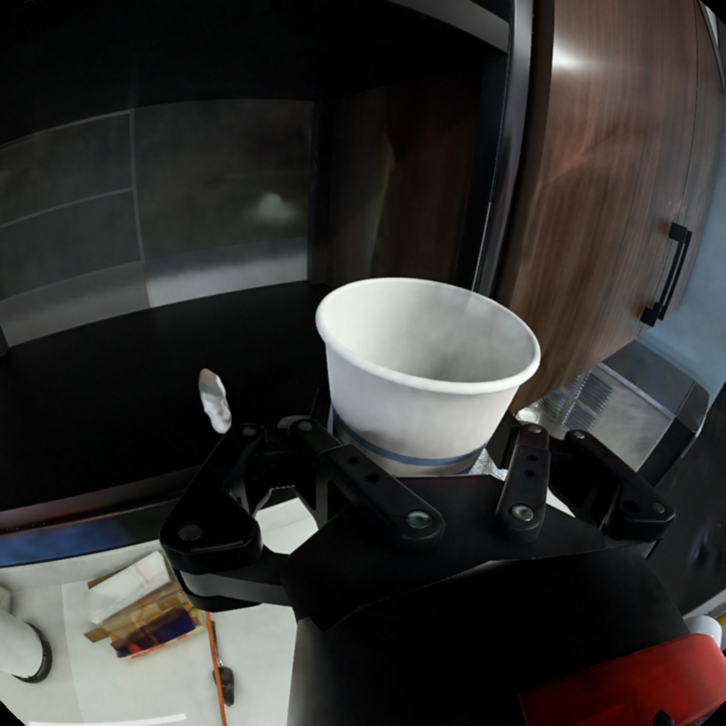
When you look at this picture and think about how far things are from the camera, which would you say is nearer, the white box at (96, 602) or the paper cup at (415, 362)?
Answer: paper cup
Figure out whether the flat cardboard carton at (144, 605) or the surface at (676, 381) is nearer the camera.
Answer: flat cardboard carton at (144, 605)
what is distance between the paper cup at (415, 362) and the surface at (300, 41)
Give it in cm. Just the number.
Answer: 23.0
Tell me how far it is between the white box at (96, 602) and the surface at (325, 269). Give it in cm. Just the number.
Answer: 84.7
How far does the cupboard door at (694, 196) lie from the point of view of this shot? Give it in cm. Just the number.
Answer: 47.2
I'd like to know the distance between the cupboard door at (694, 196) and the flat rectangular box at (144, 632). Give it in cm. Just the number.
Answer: 162.4
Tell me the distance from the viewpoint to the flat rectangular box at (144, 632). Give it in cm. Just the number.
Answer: 47.7
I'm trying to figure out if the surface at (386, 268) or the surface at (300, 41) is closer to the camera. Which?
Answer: surface at (300, 41)
